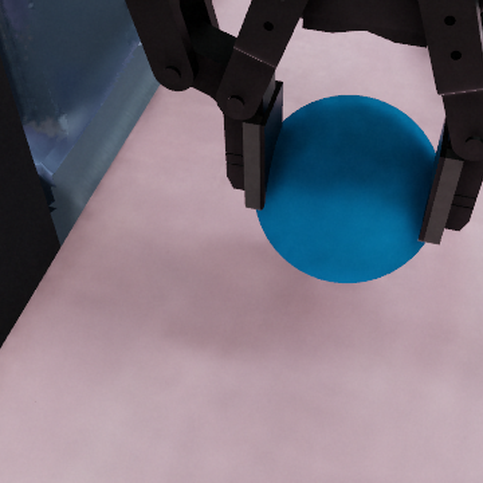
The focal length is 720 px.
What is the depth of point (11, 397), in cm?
26.3
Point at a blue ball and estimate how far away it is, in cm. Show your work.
Position in the image: (334, 172)
Edges: (334, 282), (356, 95)
Size in the image = √((356 − 334)² + (282 − 95)²) = 188 px
Actual size ≈ 5.9 cm
Distance from the camera = focal length × actual size ÷ size in the image = 720 × 5.9 ÷ 188 = 22.6 cm
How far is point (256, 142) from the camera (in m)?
0.21
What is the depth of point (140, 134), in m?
0.36
